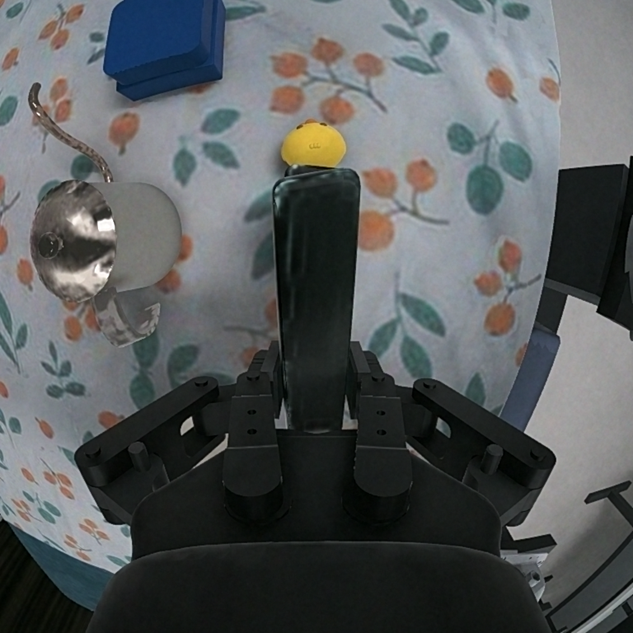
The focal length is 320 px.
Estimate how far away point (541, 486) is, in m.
0.065
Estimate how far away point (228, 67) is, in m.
0.168
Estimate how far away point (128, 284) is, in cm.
16.7
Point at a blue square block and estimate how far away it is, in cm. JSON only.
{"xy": [146, 52], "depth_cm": 12.4}
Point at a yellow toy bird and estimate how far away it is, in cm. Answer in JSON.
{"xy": [323, 149], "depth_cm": 15.8}
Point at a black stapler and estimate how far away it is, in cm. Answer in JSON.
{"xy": [322, 336], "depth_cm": 12.1}
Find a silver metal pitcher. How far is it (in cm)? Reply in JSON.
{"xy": [154, 218], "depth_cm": 16.6}
